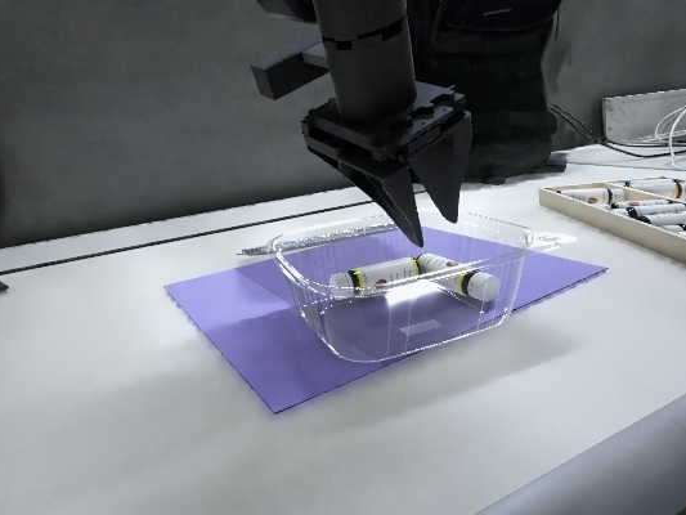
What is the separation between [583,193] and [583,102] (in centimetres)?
76.8

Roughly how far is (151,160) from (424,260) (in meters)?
0.562

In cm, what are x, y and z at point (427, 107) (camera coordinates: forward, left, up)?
(31.3, -5.7, 10.1)

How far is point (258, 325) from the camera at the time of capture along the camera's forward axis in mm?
361

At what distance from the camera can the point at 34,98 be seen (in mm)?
673

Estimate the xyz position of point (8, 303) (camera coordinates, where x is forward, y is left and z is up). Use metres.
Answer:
(0.458, 0.341, -0.047)

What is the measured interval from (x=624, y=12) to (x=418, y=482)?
56.90 inches

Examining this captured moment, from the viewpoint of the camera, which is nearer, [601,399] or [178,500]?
[178,500]

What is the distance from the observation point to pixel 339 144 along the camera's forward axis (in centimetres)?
33.8

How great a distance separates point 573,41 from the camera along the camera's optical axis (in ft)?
3.844

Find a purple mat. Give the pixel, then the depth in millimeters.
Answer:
(267,332), 347 millimeters

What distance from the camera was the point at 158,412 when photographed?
0.870 ft

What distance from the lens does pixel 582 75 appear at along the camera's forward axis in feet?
3.986

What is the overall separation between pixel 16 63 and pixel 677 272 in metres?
0.851

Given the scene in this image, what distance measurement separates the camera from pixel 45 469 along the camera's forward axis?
0.226 meters

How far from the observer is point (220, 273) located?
0.487 metres

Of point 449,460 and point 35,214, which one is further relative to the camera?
point 35,214

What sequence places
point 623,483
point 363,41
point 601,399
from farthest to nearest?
point 363,41 → point 601,399 → point 623,483
